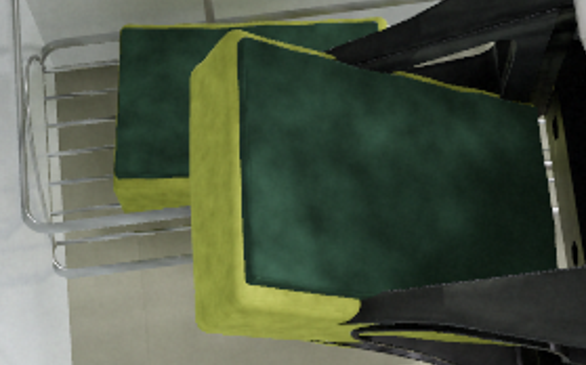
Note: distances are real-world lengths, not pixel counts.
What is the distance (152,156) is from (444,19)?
0.475 feet

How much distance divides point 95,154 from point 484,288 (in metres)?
0.239

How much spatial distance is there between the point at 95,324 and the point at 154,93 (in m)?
0.090

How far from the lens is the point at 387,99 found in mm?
310

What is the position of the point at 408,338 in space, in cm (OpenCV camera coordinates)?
(2.8, 3.8, 30.4)

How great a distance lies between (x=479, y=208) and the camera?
0.313 meters

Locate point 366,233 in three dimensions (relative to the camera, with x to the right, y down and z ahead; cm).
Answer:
(1.7, 1.2, 29.2)

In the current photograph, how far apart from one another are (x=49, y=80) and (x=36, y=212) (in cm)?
8.1

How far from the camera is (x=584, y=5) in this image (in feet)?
0.714

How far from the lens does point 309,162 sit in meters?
0.291

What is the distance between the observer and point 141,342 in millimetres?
451

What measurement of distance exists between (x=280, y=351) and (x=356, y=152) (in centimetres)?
16.5

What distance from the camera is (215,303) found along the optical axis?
0.927ft

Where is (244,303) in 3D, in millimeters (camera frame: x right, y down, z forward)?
(-11, 27, 274)

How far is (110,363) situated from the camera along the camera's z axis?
448 millimetres

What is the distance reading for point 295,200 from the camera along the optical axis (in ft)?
0.933

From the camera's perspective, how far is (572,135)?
0.329 meters
